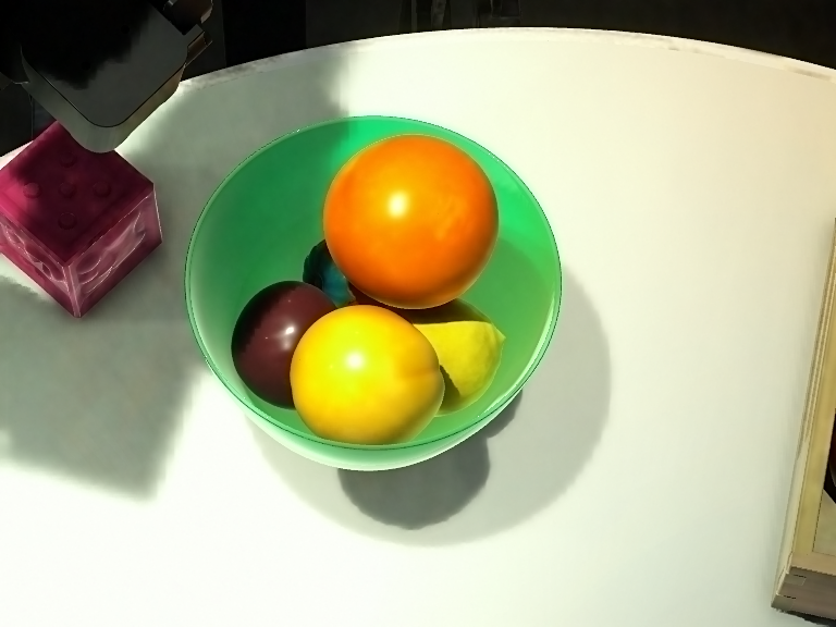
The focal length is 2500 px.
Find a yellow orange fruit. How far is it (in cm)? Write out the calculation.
Pixel: (372, 391)
Edge pixels: (289, 375), (441, 375)
Span in the image = 441 − 289 = 152 px
Real span ≈ 6.1 cm
Distance = focal length × real span ÷ span in the image = 2500 × 6.1 ÷ 152 = 100.3 cm
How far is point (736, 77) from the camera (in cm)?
114.7
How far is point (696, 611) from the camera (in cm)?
104.0
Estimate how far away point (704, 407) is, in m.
1.079
